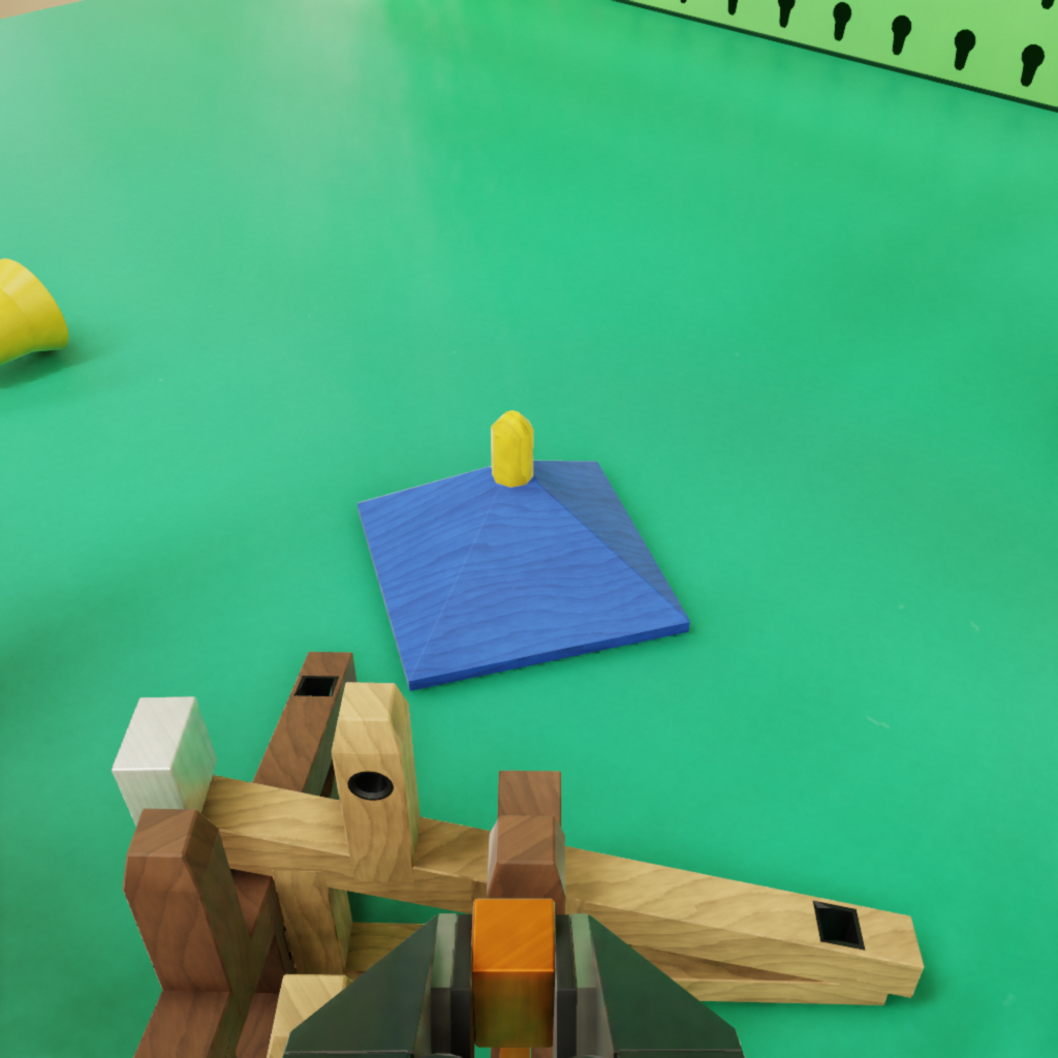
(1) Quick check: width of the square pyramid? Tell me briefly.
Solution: Something like 94 mm.
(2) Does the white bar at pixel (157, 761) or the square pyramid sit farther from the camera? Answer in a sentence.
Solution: The more distant is the square pyramid.
